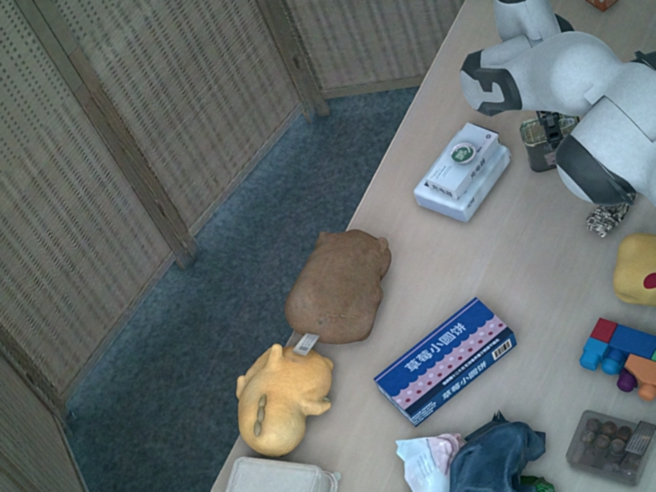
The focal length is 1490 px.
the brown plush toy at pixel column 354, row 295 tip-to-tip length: 0.20 m
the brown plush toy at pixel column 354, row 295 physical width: 0.14 m
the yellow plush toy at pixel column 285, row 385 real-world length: 0.19 m
